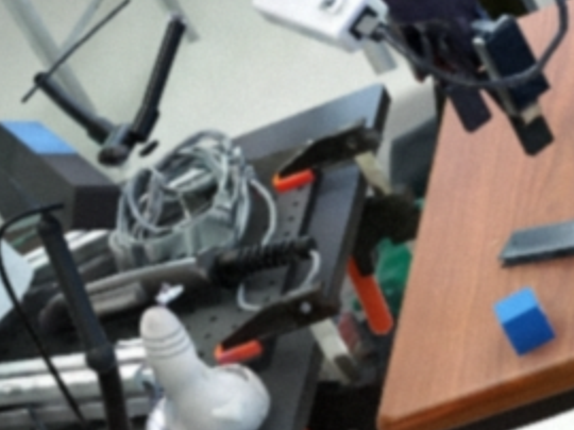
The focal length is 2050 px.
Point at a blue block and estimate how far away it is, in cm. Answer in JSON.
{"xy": [519, 311], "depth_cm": 138.9}
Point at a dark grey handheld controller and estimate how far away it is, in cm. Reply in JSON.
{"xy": [222, 230], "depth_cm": 175.8}
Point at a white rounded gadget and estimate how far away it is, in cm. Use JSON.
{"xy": [188, 416], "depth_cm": 148.7}
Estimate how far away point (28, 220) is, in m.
2.092
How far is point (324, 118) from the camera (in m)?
1.963
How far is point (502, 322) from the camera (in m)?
1.388
